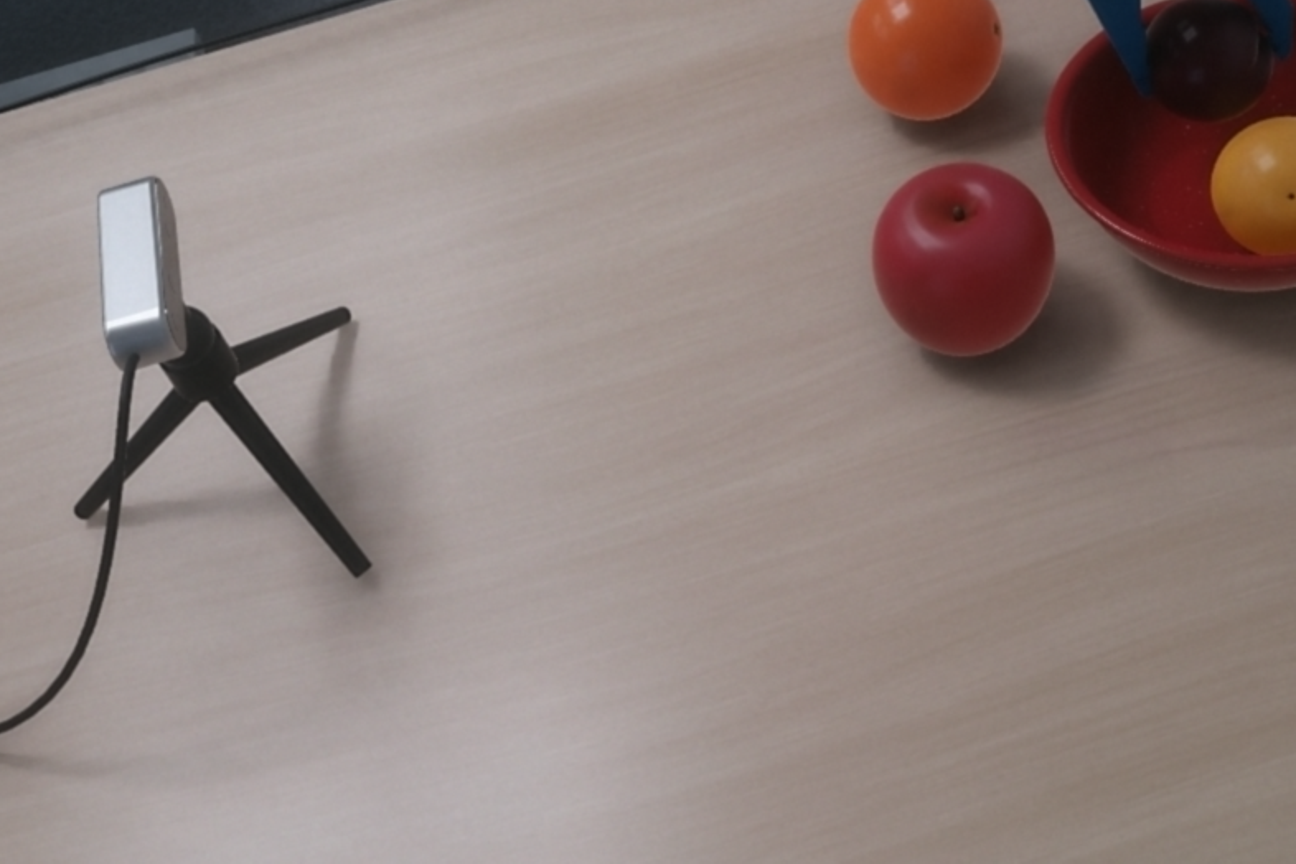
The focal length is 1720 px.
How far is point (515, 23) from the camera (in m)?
0.948
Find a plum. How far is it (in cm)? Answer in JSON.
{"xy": [1201, 83], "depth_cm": 70.9}
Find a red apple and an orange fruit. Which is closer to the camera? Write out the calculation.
Red apple: pixel (968, 238), depth ≈ 68.1 cm
Orange fruit: pixel (945, 15), depth ≈ 77.8 cm
Depths: 68.1 < 77.8
Closer to the camera: red apple
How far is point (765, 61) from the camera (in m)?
0.883
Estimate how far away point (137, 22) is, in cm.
231.5
